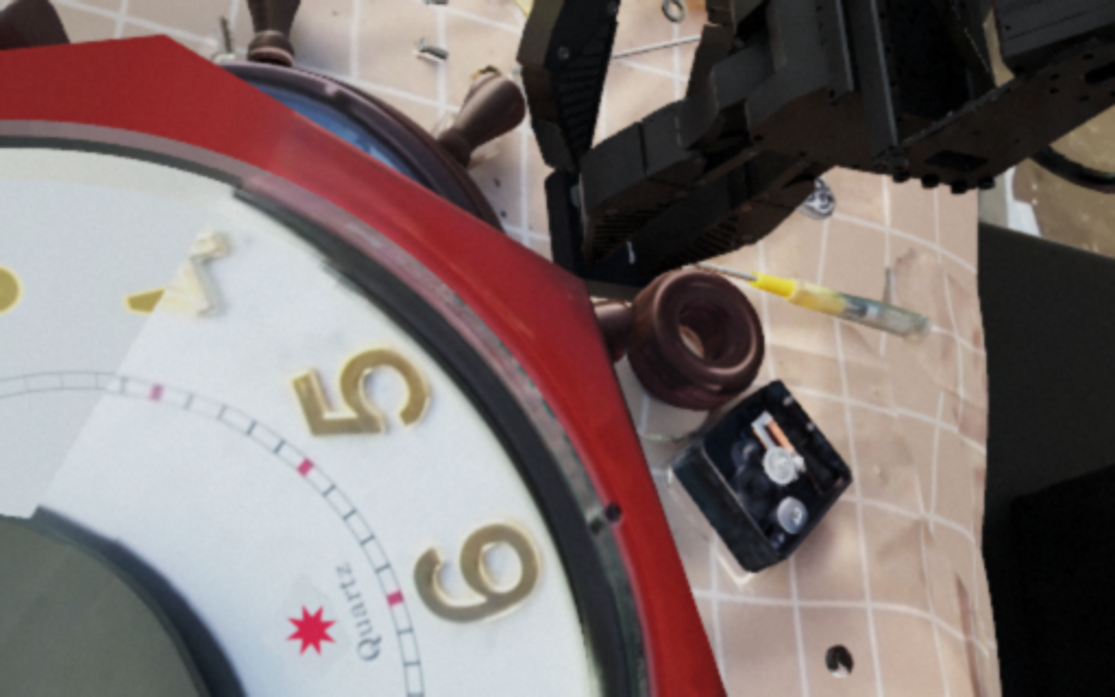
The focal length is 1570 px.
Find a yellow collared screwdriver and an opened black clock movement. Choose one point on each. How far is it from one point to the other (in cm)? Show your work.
Yellow collared screwdriver: pixel (898, 327), depth ≈ 73.8 cm
Opened black clock movement: pixel (765, 451), depth ≈ 67.2 cm
Difference across the image ≈ 8.9 cm
Depth difference = 73.8 - 67.2 = 6.6 cm
Total distance = √(difference across the image² + depth difference²) = √(8.9² + 6.6²) = 11.1 cm
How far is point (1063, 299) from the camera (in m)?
1.15
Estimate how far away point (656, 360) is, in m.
0.62
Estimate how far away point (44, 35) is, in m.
0.55
